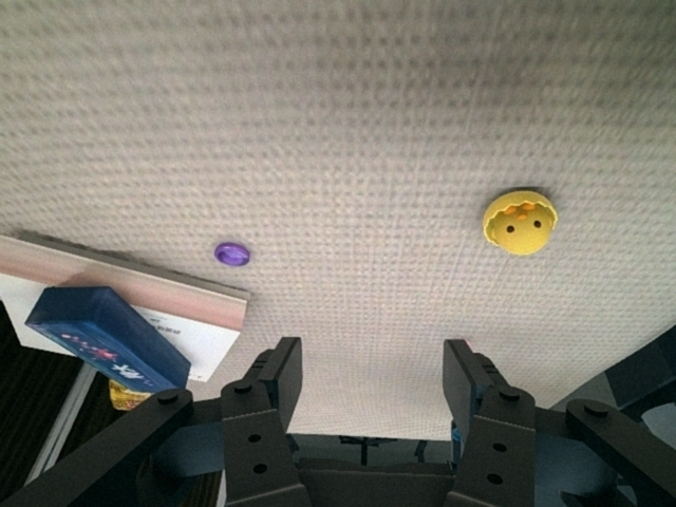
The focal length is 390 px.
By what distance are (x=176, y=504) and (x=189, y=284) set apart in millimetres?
290

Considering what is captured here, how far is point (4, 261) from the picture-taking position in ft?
1.011

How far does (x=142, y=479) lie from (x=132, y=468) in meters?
0.023

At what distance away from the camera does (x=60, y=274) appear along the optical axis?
0.321m

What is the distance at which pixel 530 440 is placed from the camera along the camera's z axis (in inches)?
2.97

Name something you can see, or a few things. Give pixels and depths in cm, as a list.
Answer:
- dark blue long box (74, 315): 29.5 cm
- small yellow toy chick (512, 228): 25.3 cm

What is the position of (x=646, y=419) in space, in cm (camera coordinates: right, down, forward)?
(44.5, 24.0, 55.9)

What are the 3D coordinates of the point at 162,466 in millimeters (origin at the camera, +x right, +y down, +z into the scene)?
(-45, 54, 99)

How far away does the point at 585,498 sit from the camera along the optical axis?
0.302ft

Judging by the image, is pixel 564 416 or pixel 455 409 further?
pixel 455 409

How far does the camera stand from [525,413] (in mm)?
93

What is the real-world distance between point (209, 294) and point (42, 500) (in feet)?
0.995

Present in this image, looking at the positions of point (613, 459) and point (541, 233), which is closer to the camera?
point (613, 459)

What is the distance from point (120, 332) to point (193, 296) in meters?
0.065

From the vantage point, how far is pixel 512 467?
2.69 inches

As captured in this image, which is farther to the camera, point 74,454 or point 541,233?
point 541,233

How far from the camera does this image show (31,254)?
317mm

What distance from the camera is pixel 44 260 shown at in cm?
31.9
